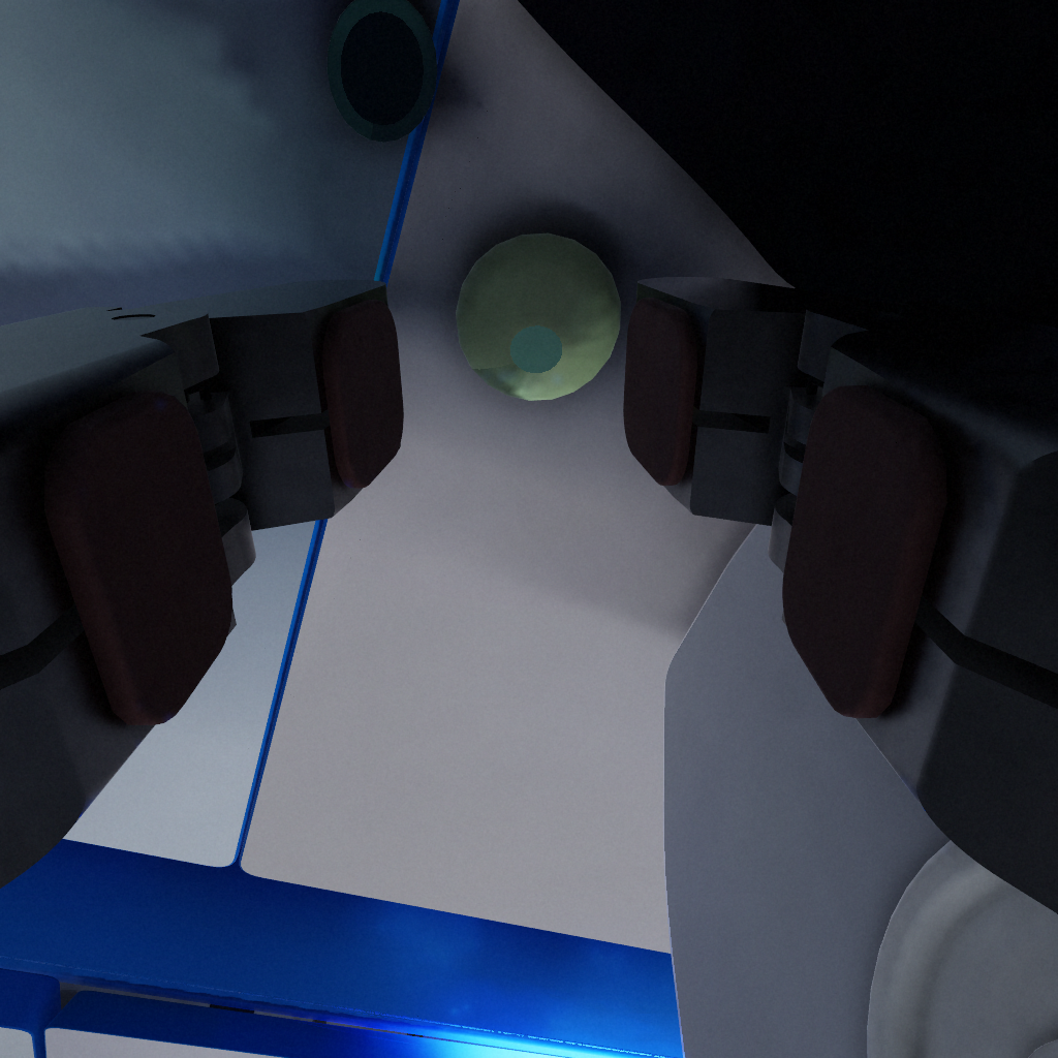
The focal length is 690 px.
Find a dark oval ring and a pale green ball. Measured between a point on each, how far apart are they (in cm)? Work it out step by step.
Dark oval ring: at (369, 48), depth ≈ 14.3 cm
Pale green ball: at (556, 287), depth ≈ 15.7 cm
Gap in the image plane ≈ 6.0 cm
Depth gap = 15.7 - 14.3 = 1.4 cm
Distance = √(gap in the image plane² + depth gap²) = √(6.0² + 1.4²) = 6.2 cm
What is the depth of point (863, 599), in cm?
6.1
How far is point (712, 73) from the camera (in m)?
0.13
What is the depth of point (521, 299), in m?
0.16
